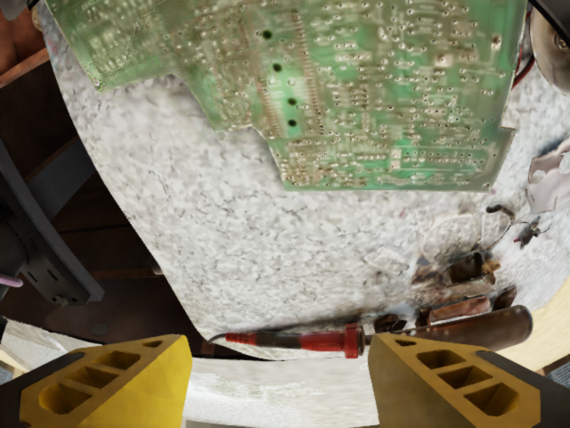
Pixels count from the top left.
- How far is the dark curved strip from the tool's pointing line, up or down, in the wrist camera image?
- 26mm up
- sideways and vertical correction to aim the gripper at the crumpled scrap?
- 205mm right, 35mm up
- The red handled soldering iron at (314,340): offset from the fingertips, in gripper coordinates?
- 28mm right, 104mm down, 116mm forward
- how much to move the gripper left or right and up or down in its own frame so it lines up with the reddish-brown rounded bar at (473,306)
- 180mm right, 79mm down
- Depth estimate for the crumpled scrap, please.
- 149mm
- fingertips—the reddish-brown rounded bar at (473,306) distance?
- 226mm
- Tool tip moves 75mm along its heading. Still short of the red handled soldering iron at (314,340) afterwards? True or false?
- True
